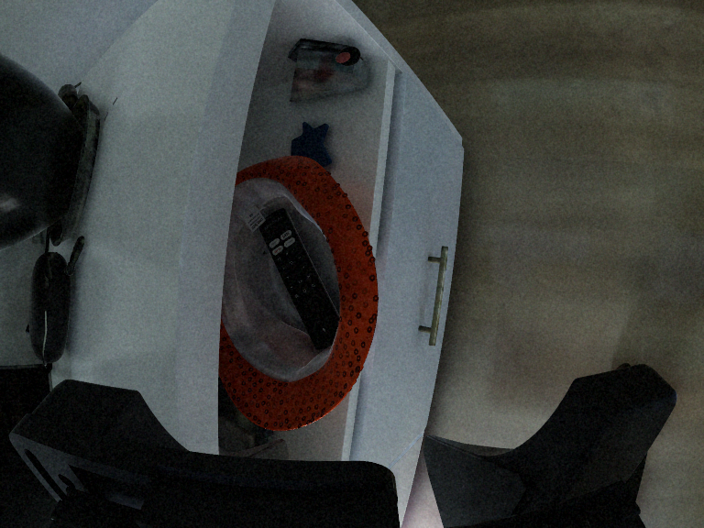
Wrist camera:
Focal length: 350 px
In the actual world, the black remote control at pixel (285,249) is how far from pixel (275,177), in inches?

~3.5 in

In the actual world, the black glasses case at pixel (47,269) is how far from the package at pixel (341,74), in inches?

~14.5 in

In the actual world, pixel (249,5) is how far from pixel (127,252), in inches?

~7.4 in

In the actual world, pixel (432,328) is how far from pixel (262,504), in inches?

~17.7 in

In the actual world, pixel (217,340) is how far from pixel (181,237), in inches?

~2.6 in

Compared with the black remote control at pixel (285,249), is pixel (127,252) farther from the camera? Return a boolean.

False

